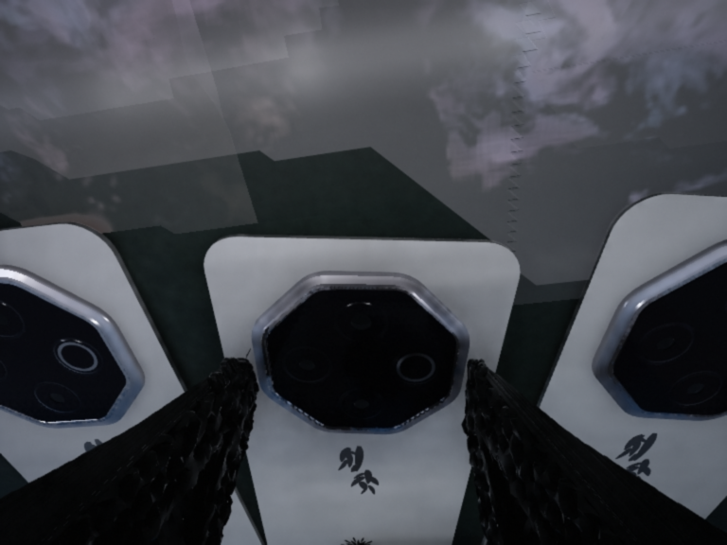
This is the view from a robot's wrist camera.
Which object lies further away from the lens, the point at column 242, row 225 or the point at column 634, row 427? the point at column 634, row 427
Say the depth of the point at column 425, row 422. 11.5 cm
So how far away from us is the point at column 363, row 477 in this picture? 12.9 cm
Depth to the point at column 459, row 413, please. 11.2 cm
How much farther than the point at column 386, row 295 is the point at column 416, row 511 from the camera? 5.0 cm
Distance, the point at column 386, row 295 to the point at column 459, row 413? 4.9 cm
